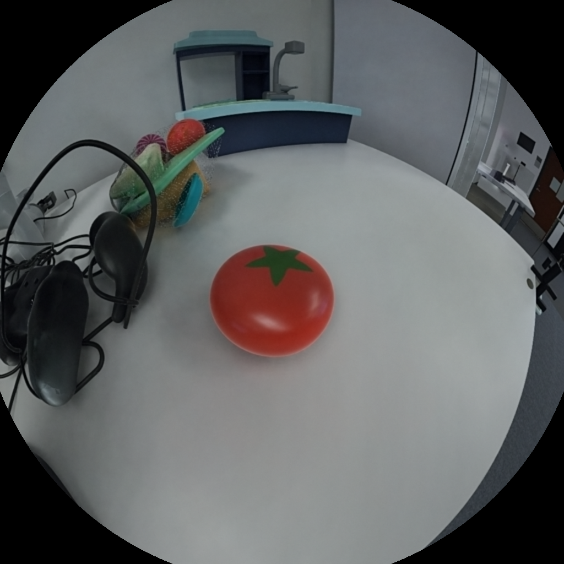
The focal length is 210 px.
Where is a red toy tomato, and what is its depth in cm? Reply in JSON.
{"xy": [289, 313], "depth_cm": 7.7}
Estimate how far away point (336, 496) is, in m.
0.060
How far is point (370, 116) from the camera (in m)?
0.438
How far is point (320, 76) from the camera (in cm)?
45.7
